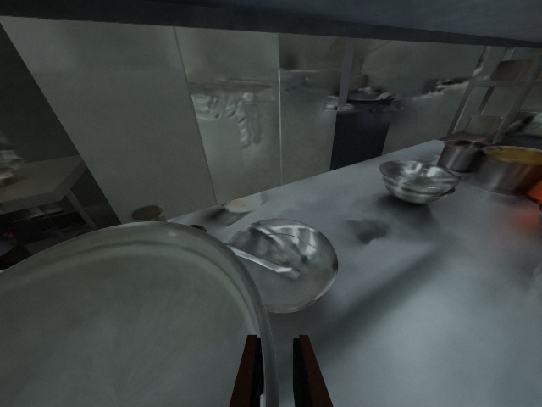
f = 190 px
**Do you know how far the fingertips are from the metal utensil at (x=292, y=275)?**
around 332 millimetres

